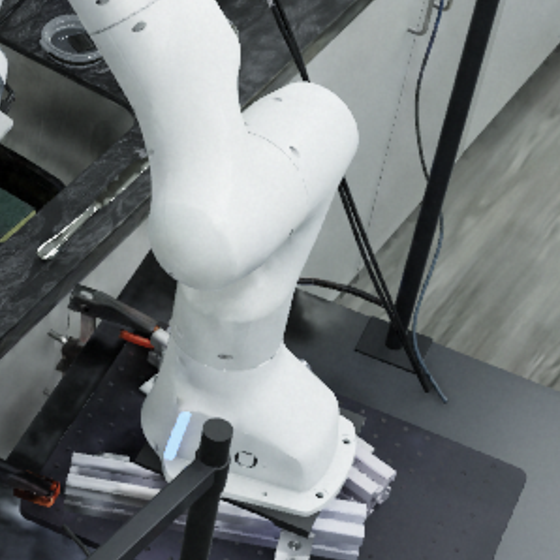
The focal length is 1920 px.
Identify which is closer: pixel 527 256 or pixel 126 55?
pixel 126 55

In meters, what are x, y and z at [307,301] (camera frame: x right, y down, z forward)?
(0.031, 0.025, 2.197)

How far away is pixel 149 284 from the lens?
2179 mm

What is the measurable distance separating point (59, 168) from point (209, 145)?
866 millimetres

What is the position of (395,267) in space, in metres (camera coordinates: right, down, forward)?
(0.212, -0.022, 3.520)

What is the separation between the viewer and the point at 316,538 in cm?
190.7

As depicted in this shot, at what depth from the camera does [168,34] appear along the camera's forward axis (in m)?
1.638

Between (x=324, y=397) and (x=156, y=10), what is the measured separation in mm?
474

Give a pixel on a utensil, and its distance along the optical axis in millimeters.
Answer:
[55,247], 2176 millimeters

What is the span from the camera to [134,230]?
2280mm

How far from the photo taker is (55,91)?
2442mm

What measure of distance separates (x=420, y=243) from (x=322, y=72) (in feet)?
2.168

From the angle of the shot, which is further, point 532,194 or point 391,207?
point 532,194

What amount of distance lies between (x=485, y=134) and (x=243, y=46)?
1.405m

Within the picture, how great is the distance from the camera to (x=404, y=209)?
3.407 metres

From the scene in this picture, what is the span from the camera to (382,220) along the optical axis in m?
3.306

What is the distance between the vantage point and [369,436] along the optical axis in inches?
80.79
